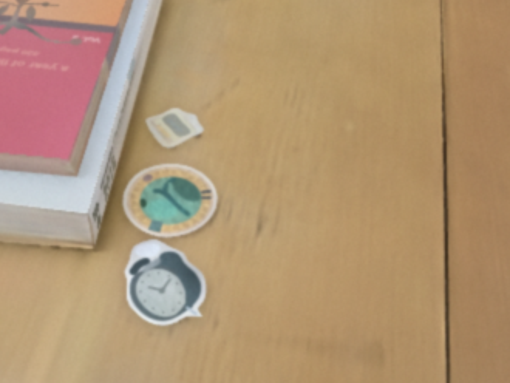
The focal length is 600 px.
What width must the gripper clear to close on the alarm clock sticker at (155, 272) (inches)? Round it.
2 in.
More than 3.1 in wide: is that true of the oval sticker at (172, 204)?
Nope.
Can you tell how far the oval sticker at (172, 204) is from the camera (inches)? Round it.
16 in.
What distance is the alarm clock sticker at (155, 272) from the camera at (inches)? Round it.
15 in.
